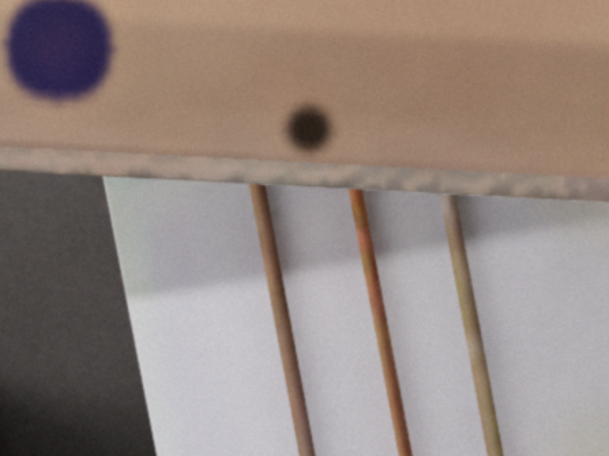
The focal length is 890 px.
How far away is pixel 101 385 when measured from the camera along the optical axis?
655mm

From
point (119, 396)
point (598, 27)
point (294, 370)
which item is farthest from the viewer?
point (119, 396)

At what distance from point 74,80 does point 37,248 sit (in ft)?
1.953

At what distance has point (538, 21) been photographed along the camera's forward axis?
8.3 cm

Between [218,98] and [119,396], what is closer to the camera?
[218,98]

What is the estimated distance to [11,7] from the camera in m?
0.085

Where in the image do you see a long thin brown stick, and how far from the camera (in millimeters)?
(369, 256), 185 millimeters

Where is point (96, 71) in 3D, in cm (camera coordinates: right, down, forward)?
(-2.0, -1.5, 8.5)

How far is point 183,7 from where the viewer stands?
8.5 centimetres

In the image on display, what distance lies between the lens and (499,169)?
3.33 inches

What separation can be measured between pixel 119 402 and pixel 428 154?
603mm

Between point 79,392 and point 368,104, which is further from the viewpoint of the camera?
point 79,392

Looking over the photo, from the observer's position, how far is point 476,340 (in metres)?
0.184

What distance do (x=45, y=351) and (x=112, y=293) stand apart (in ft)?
0.211

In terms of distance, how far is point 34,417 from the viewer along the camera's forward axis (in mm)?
659

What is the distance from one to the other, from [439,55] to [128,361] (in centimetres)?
59.8

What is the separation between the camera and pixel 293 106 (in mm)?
85

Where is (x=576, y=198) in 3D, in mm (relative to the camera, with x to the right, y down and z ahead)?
(27, -3, 85)
